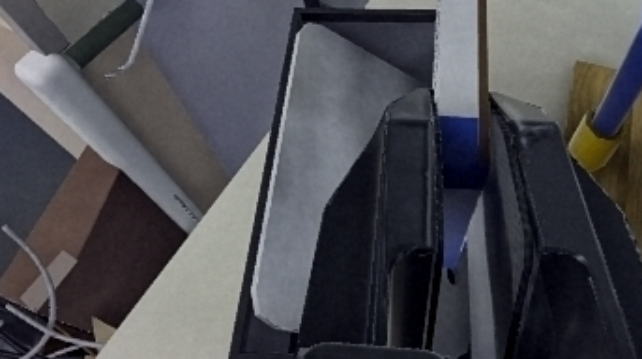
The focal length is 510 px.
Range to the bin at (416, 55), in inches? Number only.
8.9
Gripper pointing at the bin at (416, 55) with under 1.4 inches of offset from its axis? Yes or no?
No.
